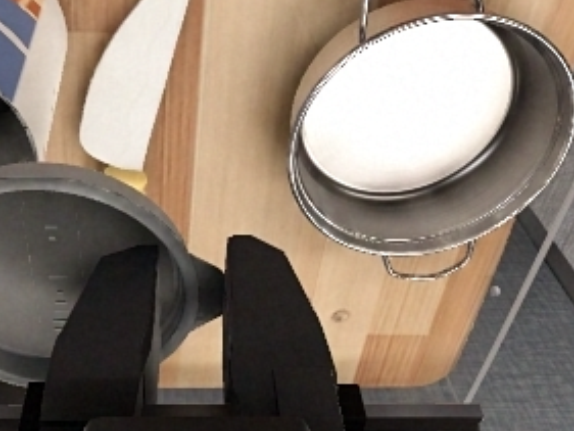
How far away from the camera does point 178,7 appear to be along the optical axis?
23.0 centimetres

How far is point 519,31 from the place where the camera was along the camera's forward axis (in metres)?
0.233

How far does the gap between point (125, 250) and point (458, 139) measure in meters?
0.176

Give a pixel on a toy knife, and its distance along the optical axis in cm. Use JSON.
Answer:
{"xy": [105, 131], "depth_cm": 25.0}

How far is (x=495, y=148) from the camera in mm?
289

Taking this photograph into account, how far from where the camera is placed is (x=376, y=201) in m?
0.295

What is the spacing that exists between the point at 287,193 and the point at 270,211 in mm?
11

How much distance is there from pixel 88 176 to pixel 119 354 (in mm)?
37

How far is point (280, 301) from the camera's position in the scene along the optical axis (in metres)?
0.133

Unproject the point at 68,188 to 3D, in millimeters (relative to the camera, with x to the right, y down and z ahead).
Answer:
(-42, -5, 129)

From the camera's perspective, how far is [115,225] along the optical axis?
0.474ft

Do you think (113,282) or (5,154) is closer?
(113,282)

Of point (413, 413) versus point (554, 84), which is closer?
point (413, 413)

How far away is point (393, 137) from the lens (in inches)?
11.05

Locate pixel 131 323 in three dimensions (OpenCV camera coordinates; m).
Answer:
(-0.028, 0.020, 0.125)

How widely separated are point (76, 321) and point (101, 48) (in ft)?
0.463

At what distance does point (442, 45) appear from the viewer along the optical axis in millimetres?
259

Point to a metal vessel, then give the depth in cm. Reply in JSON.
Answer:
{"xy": [415, 162], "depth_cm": 28.9}
